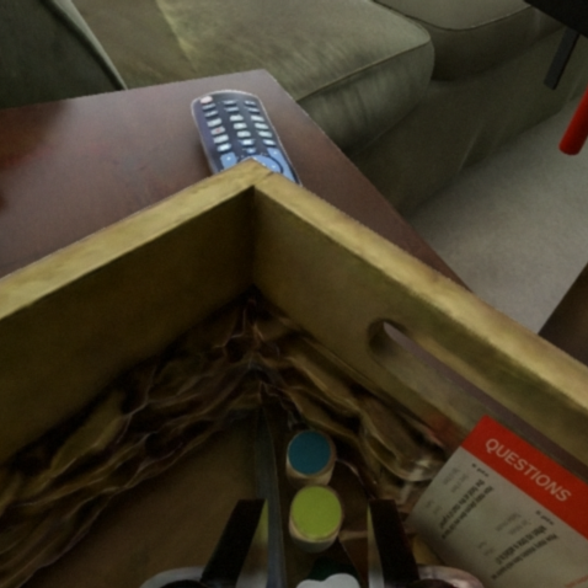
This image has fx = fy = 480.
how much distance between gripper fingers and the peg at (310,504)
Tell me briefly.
4.4 cm.
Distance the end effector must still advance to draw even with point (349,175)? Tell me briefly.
Close to 21.9 cm.
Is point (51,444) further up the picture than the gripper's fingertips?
Yes.
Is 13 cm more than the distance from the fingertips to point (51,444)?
Yes.
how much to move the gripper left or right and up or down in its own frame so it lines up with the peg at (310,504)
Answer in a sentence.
The alignment correction needed for the peg at (310,504) in the end effector's frame is 0.4 cm left and 1.1 cm down.
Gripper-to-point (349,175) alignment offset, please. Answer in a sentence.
1.3 cm right and 14.1 cm up should do it.
